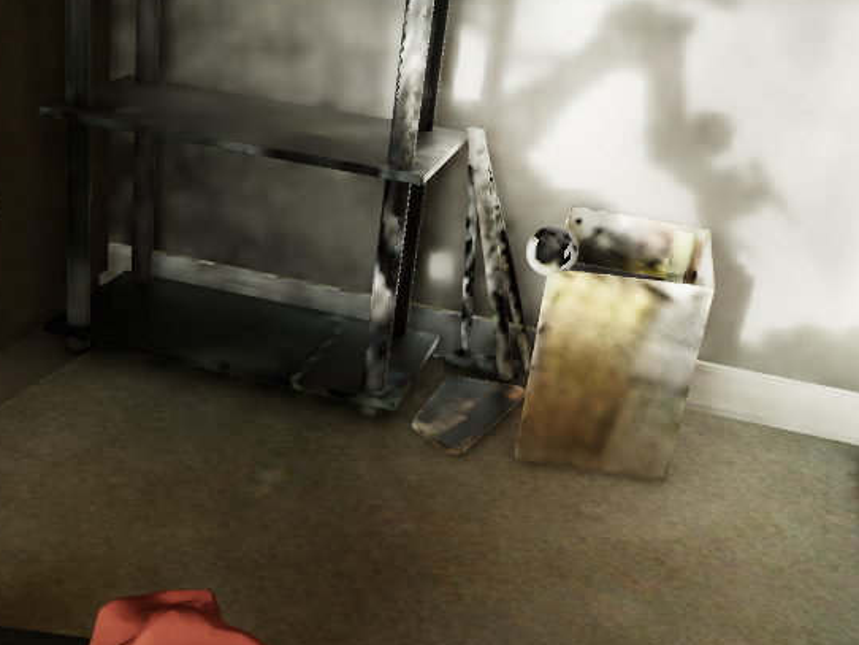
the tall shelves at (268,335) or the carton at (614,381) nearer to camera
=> the carton
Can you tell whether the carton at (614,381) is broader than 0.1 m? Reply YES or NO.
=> YES
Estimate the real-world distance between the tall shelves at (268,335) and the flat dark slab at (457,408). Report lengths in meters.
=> around 0.35 m
